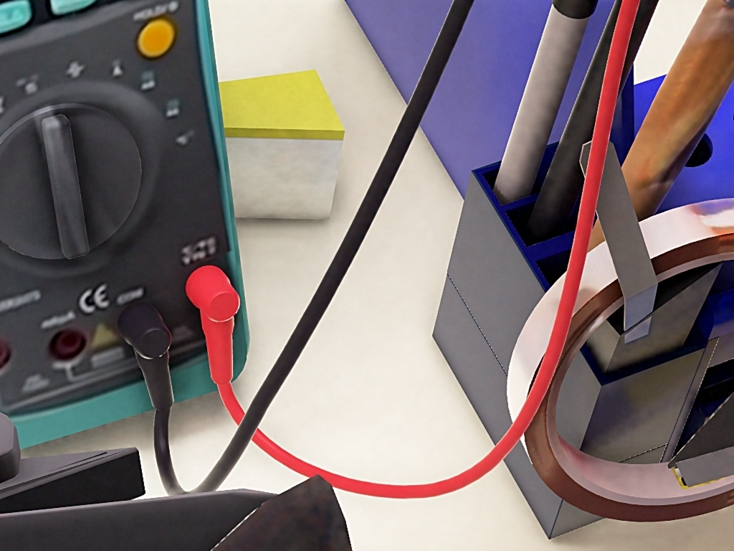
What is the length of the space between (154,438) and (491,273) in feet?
0.303

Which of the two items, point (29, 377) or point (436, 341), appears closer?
point (29, 377)

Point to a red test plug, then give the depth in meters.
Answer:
(216, 311), 0.686 meters

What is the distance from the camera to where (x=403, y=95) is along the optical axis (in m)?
0.786

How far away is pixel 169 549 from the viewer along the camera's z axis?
19.5 centimetres

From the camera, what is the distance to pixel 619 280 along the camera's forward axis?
24.45 inches

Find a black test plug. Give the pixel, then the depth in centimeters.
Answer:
(135, 323), 68.5 centimeters

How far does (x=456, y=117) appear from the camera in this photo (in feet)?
2.479

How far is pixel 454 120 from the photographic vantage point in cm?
75.8

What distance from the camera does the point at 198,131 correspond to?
678 millimetres

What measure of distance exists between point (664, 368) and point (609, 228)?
0.192 ft

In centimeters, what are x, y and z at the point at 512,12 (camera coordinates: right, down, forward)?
(3.6, -6.5, 70.2)

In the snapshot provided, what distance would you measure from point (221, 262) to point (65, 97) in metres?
0.063

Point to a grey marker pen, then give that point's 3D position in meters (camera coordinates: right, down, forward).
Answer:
(551, 59), at (0.042, -0.049, 0.645)

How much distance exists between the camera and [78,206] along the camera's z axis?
0.667 m

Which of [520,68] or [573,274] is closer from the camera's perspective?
[573,274]

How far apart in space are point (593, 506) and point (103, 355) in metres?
0.125

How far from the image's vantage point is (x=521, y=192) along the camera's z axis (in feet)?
2.233

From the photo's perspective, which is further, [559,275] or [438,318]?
[438,318]

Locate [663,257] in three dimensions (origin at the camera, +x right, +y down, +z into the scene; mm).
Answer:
(66, -4, 626)
